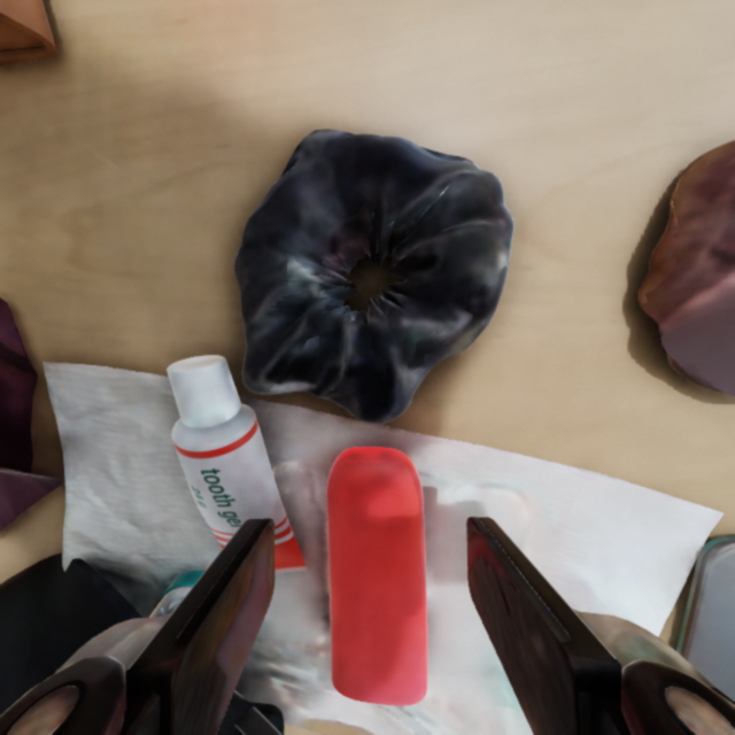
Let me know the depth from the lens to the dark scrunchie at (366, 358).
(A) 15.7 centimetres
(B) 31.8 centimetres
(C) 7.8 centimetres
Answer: (C)
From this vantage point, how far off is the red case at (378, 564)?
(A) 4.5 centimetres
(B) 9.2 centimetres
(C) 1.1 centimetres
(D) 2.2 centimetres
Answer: (B)
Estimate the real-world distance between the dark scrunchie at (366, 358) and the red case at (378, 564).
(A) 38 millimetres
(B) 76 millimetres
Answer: (B)
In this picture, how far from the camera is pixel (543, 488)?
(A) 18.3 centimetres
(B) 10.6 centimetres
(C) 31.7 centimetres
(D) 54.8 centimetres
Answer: (B)
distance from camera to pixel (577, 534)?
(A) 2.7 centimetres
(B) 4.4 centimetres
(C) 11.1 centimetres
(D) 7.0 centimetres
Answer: (C)
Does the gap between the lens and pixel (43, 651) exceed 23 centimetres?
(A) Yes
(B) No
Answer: (B)
